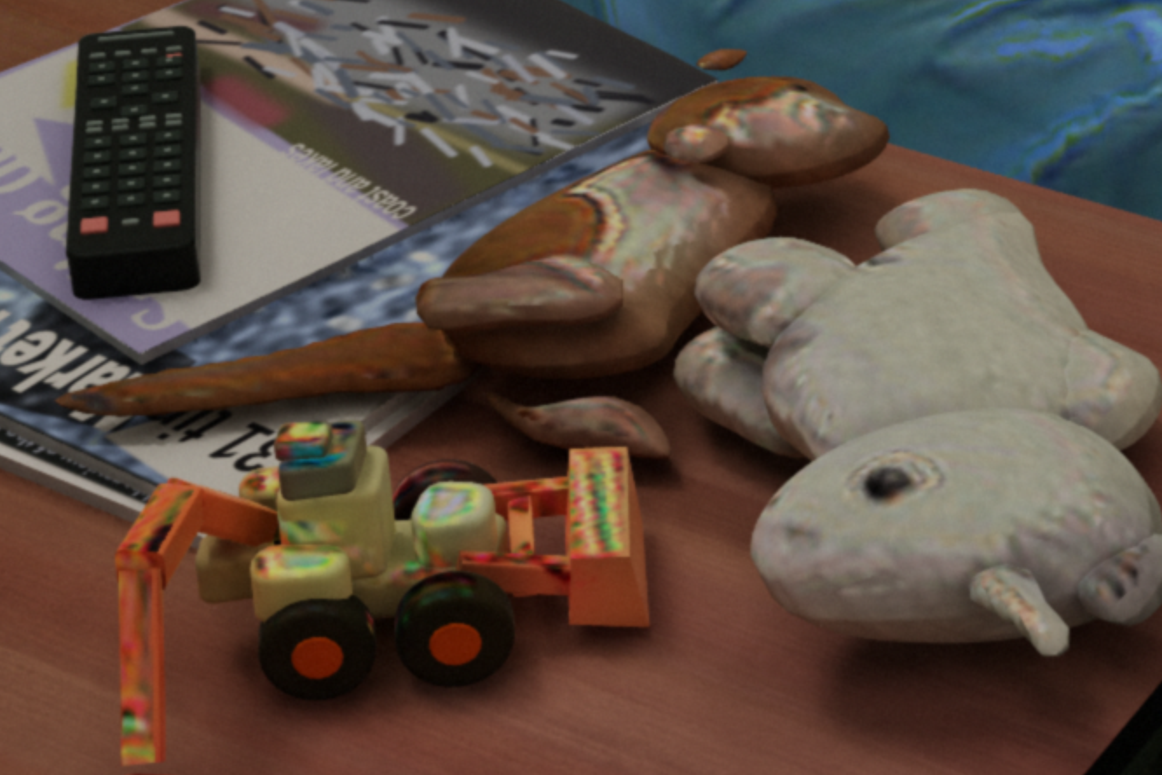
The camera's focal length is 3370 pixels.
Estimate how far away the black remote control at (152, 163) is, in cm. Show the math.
Physical size ≈ 4.4 cm
Edges: (71, 163), (200, 163)
Apparent size = 200 − 71 = 129 px
Depth = focal length × physical size / apparent size = 3370 × 4.4 / 129 = 114.9 cm
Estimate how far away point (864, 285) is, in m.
1.039
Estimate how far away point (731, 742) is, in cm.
95.6
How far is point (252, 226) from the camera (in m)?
1.165
